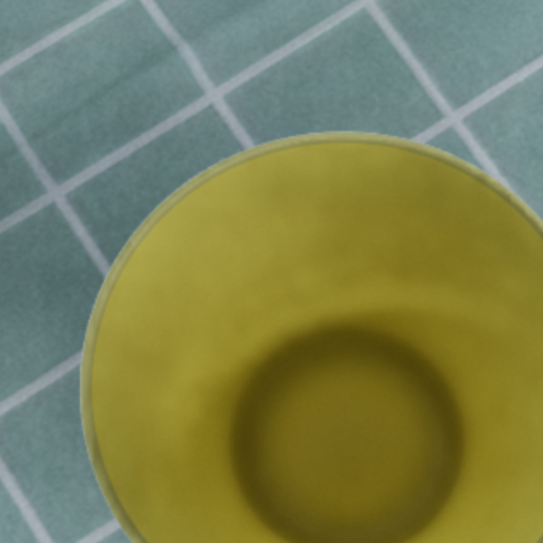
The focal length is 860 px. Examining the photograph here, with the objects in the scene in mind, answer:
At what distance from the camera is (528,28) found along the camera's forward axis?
23.1 centimetres

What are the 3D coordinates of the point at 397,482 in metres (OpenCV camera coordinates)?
(0.029, 0.049, 0.194)

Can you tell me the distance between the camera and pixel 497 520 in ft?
0.459

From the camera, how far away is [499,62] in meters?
0.229

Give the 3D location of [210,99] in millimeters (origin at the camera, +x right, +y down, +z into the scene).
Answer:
(-15, -42, 232)

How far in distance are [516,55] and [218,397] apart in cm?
11.9

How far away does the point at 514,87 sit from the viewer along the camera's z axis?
0.743 ft

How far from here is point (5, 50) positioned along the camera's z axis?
0.795ft

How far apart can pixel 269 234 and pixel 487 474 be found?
0.064 m

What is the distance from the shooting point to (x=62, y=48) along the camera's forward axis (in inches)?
9.49

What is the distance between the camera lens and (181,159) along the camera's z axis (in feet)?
0.748

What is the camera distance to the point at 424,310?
180mm

